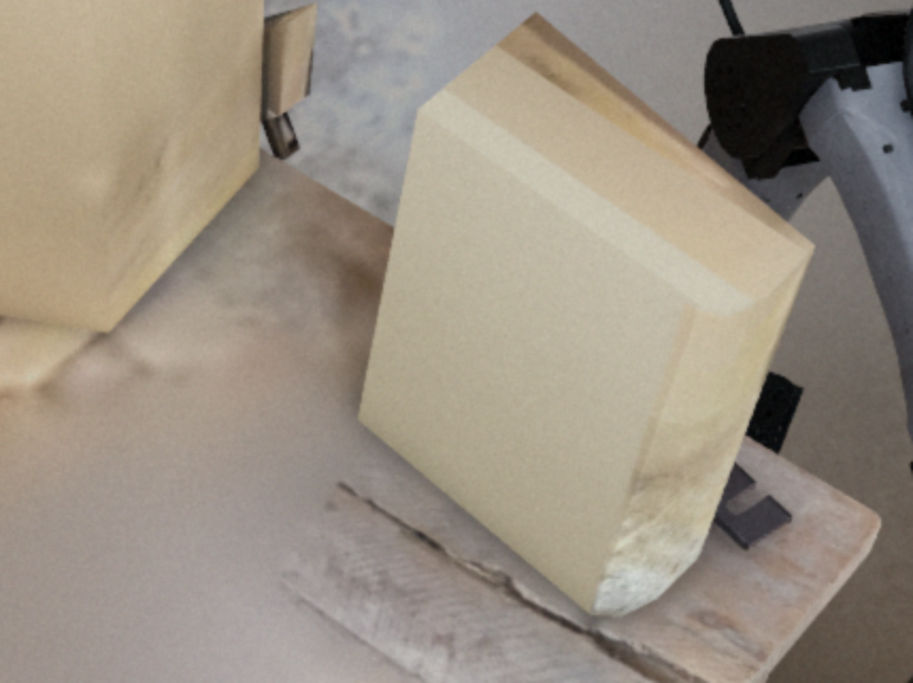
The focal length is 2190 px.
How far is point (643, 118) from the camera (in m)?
0.825
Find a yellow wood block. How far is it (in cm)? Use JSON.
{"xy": [539, 352], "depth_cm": 85.0}
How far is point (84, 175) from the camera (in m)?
0.937
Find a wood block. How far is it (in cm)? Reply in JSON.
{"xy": [118, 54], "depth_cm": 89.8}
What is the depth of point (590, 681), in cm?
89.7
